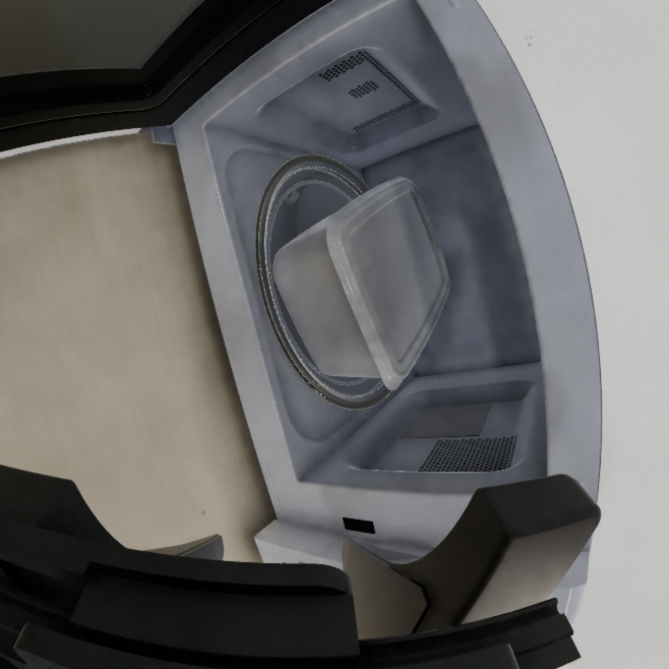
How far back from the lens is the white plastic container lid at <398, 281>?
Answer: 288 millimetres
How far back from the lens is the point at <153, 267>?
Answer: 245 millimetres
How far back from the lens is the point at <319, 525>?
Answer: 258 millimetres
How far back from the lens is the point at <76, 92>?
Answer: 138 millimetres
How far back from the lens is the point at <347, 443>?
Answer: 314 millimetres
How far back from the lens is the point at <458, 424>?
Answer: 322 millimetres
